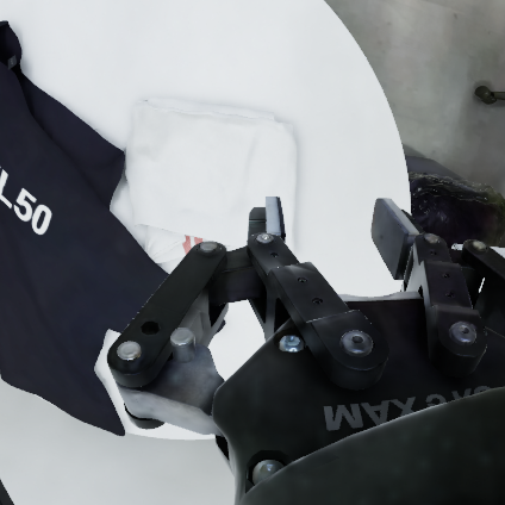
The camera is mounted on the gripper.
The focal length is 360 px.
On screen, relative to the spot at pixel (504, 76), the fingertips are lower.
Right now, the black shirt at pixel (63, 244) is 38.0 cm from the gripper tips.
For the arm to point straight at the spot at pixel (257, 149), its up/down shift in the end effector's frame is 2.3 cm down.
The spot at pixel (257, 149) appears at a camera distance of 34.9 cm.
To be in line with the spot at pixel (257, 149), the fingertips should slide 3.1 cm to the left.
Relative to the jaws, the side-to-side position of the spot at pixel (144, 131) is 14.6 cm to the left.
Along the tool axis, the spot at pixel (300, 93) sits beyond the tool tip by 19.4 cm.
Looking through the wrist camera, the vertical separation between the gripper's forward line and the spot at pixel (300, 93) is 3.2 cm up.
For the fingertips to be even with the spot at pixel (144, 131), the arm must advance 19.9 cm.
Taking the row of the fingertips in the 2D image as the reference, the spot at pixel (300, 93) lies above it.
